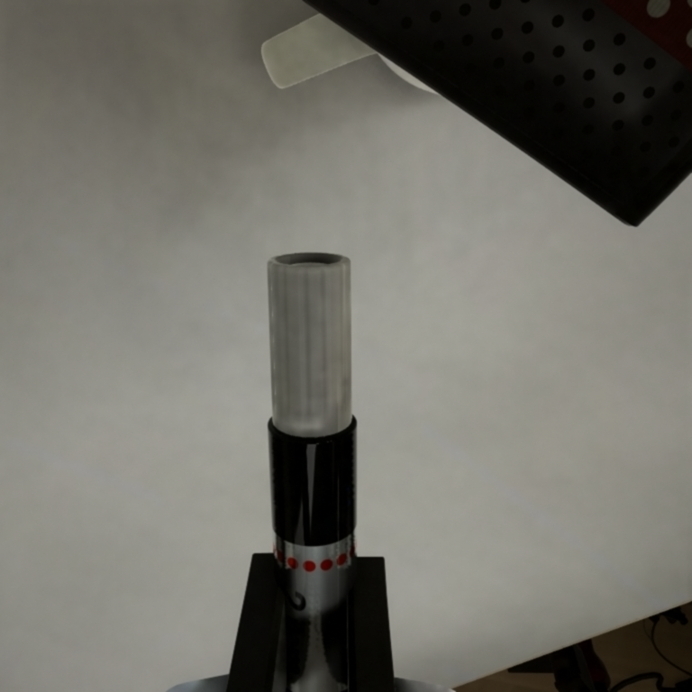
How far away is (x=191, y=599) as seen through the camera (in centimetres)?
41.0

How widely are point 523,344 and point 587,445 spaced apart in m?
0.076

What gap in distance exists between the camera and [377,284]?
0.308 m

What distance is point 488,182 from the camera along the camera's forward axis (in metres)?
0.285

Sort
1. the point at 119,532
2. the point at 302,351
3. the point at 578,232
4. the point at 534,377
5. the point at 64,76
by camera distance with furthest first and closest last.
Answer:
the point at 119,532 > the point at 534,377 > the point at 578,232 > the point at 64,76 > the point at 302,351

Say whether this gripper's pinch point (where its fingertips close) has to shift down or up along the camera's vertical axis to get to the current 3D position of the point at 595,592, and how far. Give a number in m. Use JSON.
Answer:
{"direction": "down", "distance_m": 0.108}

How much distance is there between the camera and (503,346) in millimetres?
322

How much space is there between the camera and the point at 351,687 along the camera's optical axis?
0.095 m

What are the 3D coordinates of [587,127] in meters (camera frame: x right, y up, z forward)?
(0.050, 0.046, 0.131)

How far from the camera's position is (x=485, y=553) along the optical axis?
38.7cm

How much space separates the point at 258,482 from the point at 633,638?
4.714 feet

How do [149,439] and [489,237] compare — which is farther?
[149,439]

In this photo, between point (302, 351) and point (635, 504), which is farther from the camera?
point (635, 504)

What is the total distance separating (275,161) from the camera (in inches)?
11.13

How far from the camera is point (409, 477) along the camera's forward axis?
0.361m

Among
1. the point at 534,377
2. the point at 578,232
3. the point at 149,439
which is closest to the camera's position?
the point at 578,232

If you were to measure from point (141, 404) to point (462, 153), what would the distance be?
21.1 cm

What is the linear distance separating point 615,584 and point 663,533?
47 mm

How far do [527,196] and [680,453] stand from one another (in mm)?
176

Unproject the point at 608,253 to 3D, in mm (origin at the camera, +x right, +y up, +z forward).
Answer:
(125, 44, 299)

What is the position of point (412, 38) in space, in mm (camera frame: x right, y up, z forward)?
(13, 63, 128)

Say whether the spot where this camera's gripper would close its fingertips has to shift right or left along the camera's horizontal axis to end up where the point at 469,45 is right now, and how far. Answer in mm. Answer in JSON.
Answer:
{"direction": "right", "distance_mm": 30}

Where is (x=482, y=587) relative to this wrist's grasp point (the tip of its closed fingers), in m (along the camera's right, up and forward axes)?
(0.092, -0.104, 0.275)

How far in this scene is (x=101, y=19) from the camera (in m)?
0.258

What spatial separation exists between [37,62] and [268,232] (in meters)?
0.119

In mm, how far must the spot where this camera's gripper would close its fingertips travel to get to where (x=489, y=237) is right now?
212

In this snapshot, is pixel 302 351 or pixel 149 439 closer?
pixel 302 351
